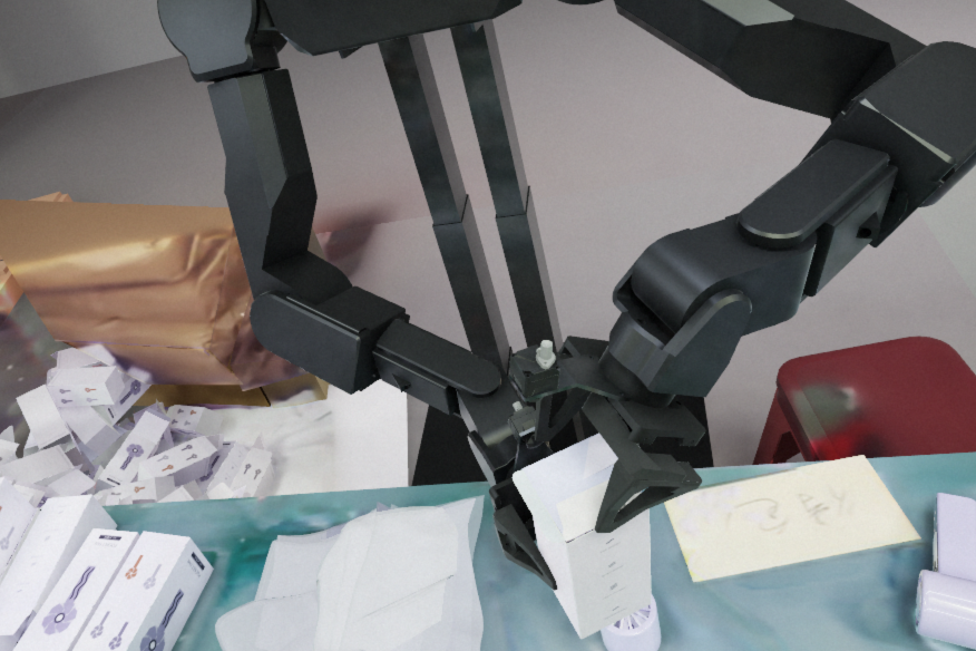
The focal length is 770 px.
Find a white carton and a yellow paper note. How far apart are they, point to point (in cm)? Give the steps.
White carton: pixel (157, 595), depth ≈ 87.1 cm
Yellow paper note: pixel (715, 520), depth ≈ 83.5 cm
Difference in the image plane ≈ 62.6 cm
Depth difference = 87.1 − 83.5 = 3.6 cm
Straight-line distance = √(difference in the image plane² + depth difference²) = √(62.6² + 3.6²) = 62.7 cm
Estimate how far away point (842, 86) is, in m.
0.689
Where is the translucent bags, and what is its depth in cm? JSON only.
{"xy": [368, 604], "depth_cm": 78.1}
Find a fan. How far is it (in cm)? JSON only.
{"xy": [950, 602], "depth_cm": 66.1}
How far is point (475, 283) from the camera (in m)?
1.181
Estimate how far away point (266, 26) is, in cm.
83.4
